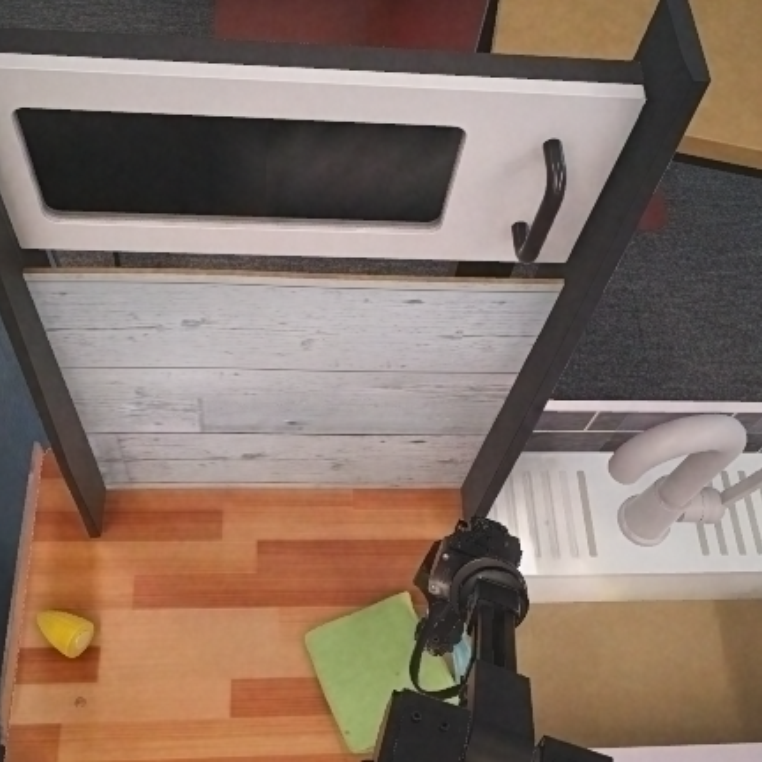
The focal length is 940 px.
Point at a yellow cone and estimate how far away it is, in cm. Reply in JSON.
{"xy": [64, 628], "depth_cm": 74.6}
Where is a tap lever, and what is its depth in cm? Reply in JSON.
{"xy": [709, 515], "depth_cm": 83.1}
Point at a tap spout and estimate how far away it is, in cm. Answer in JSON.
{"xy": [709, 443], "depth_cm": 67.5}
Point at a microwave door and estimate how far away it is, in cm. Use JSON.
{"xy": [221, 152], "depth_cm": 47.4}
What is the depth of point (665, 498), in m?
0.80
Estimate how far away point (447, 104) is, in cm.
44.7
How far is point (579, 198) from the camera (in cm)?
51.4
